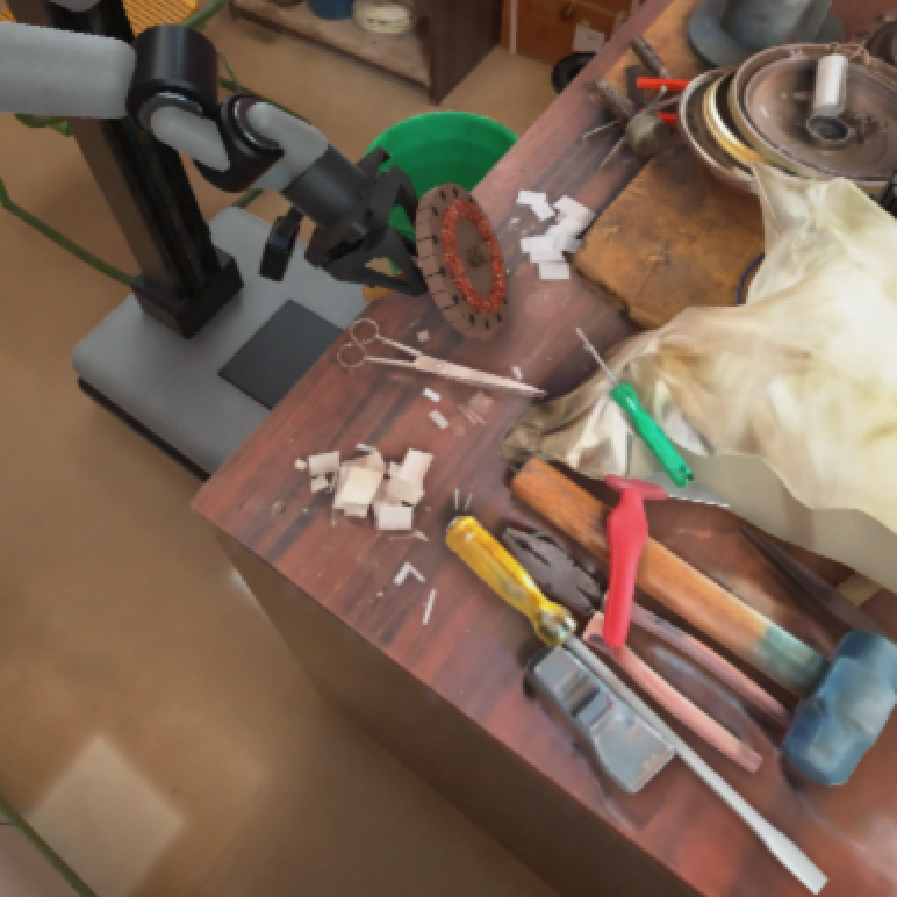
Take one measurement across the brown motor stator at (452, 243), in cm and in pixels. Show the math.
True span ≈ 13.1 cm
Opposite edges: (427, 192), (497, 332)
Span in the image = √((497 − 427)² + (332 − 192)²) = 157 px
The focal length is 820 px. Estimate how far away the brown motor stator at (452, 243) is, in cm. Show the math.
Distance from the camera = focal length × true span ÷ span in the image = 820 × 13.1 ÷ 157 = 68.4 cm
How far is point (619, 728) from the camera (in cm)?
52.4
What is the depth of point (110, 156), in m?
1.161
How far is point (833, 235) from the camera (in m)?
0.587
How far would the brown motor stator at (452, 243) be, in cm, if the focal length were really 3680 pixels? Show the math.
Distance from the camera = focal length × true span ÷ span in the image = 3680 × 13.1 ÷ 157 = 307.1 cm
